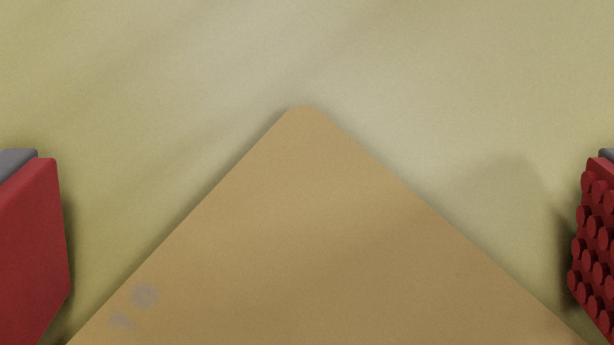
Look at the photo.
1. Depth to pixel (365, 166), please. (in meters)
Roughly 0.109 meters from the viewpoint.
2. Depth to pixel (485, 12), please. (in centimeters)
11.8 centimeters, roughly.
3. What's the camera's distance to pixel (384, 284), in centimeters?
About 10.6 centimeters.
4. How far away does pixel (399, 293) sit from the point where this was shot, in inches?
I'd say 4.2 inches.
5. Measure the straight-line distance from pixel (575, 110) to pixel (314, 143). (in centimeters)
Close to 4.3 centimeters.
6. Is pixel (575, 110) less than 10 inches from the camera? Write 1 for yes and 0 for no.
1
